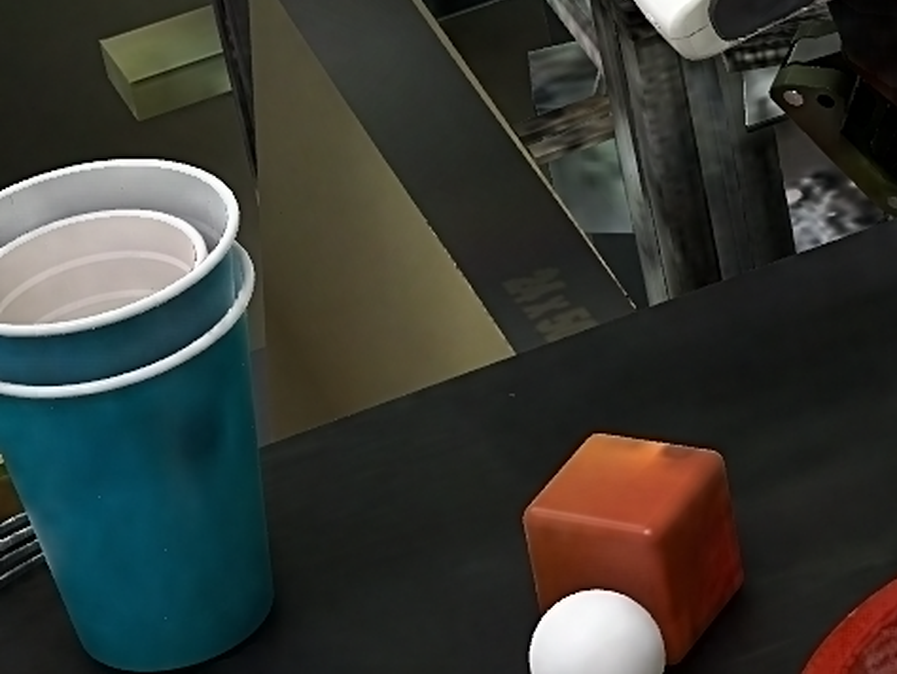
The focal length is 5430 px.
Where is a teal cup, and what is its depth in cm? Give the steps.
Position in the image: (131, 476)
Edges: (7, 467), (259, 452)
Span in pixels = sqrt((259 - 7)**2 + (467 - 452)**2) = 252 px
Actual span ~ 7.6 cm
Distance = focal length * actual span / span in pixels = 5430 * 7.6 / 252 = 163.8 cm
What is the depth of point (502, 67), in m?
3.480
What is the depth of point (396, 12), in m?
2.165
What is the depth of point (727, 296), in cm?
179.8
